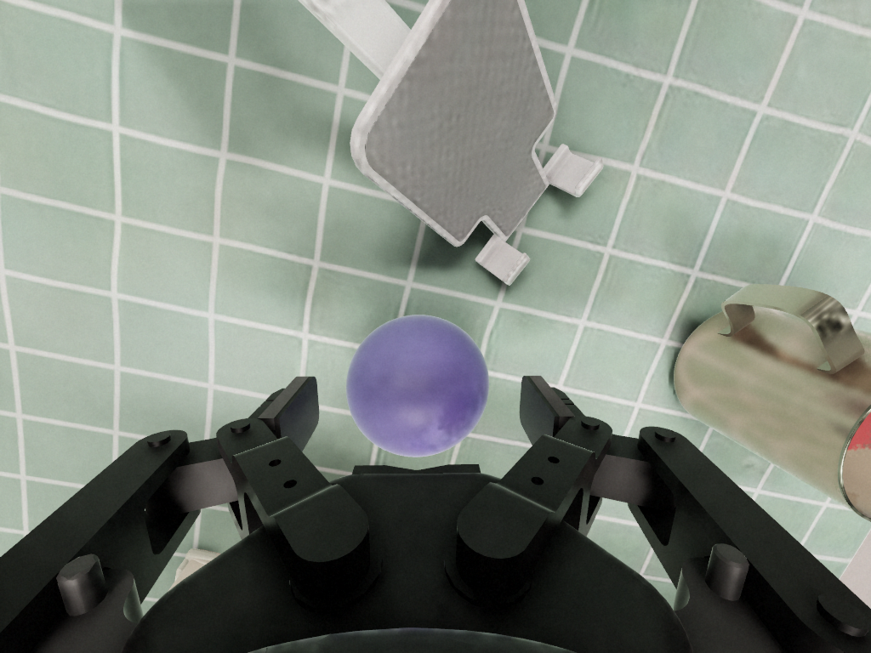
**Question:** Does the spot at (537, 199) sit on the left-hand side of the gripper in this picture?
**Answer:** no

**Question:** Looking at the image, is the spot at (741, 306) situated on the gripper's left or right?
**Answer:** right

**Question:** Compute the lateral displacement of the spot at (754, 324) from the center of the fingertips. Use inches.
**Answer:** 6.2 in to the right

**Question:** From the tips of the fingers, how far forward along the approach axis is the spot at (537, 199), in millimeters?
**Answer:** 33 mm

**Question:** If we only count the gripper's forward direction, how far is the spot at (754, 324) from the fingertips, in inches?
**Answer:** 0.5 in

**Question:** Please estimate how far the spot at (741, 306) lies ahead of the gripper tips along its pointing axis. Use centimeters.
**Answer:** 0.7 cm

